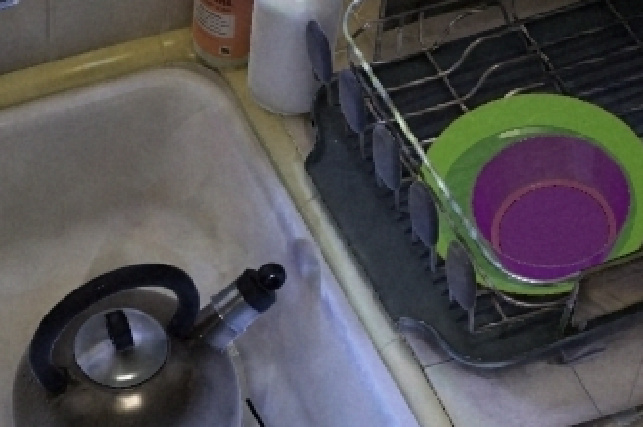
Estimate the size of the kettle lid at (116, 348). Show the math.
Actual size: about 7.6 cm
Opposite edges: (73, 348), (168, 348)
Size in pixels = 168 - 73 = 95 px
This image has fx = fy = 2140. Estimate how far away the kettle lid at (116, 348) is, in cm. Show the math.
Depth = focal length * actual size / size in pixels = 2140 * 7.6 / 95 = 171.2 cm
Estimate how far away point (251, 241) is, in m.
1.84
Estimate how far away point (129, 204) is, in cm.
193.5
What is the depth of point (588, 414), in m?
1.63
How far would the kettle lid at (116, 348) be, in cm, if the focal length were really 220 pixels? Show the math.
Depth = focal length * actual size / size in pixels = 220 * 7.6 / 95 = 17.6 cm
